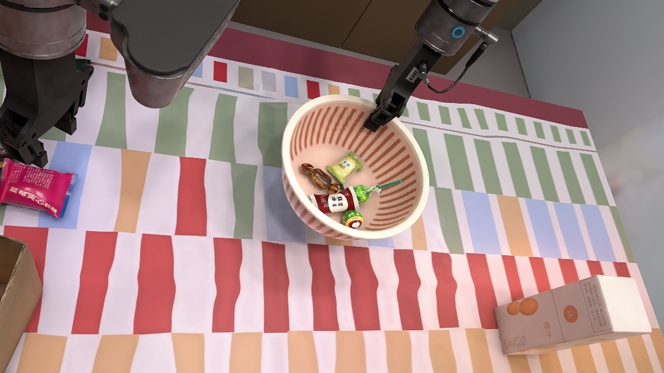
The distance between the lens and the green lollipop at 366,193 is 63.8 centimetres.
As far as I can tell, the surface at 512,4 is 176.2 centimetres from the camera.
The nearer to the camera, of the brown twist wrapped chocolate at 332,189 and the magenta snack packet at 41,189, is the magenta snack packet.
The distance between the lens and the surface at 349,167 is 65.6 centimetres.
Of the surface at 347,104 and the surface at 4,340, the one with the larger depth is the surface at 347,104.
Of the surface at 18,10 and the surface at 260,3, the more distant from the viewpoint is the surface at 260,3.
Measured from the camera, the surface at 124,52 is 24.9 centimetres away.
As the crow flies, the magenta snack packet at 41,189 to the brown twist wrapped chocolate at 332,189 is 33.2 centimetres.
